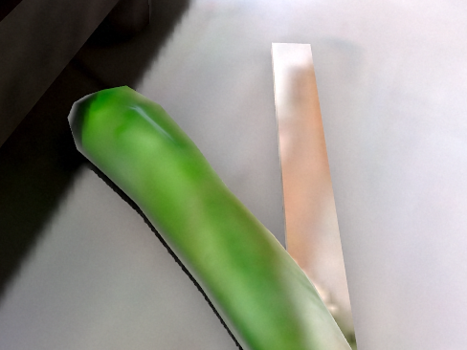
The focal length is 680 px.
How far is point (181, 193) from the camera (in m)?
0.13
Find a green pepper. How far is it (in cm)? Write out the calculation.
Position in the image: (233, 277)
Endpoints: (176, 256), (242, 202)
Span in the image = sqrt((242 - 176)^2 + (256 - 202)^2) = 85 px
Real span: about 1.6 cm
Depth = focal length * real span / span in the image = 680 * 1.6 / 85 = 12.8 cm
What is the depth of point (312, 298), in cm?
11.5
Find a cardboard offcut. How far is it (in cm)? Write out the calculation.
Position in the image: (309, 157)
Endpoints: (282, 201), (332, 193)
Span in the image = sqrt((332 - 282)^2 + (201 - 193)^2) = 51 px
Real span: about 1.1 cm
Depth = focal length * real span / span in the image = 680 * 1.1 / 51 = 14.7 cm
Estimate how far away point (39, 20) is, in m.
0.14
